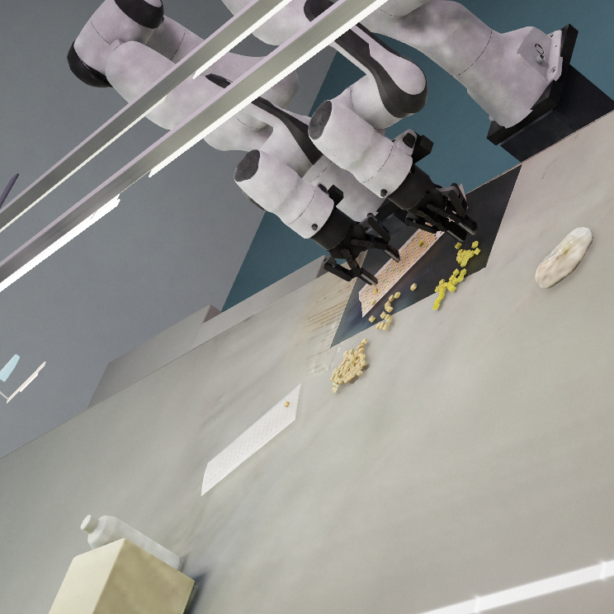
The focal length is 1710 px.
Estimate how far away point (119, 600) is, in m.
3.021
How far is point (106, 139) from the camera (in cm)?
267.2
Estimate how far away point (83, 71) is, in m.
3.177
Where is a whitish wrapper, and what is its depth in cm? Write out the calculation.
Pixel: (568, 254)
Edge pixels: (538, 284), (592, 231)
Size in pixels = √((592 - 538)² + (284 - 231)²) = 76 px
Actual size ≈ 11.8 cm
Depth = focal length × actual size / size in pixels = 1710 × 11.8 / 76 = 265.5 cm
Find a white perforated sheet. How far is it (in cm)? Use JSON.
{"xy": [241, 445], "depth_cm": 333.1}
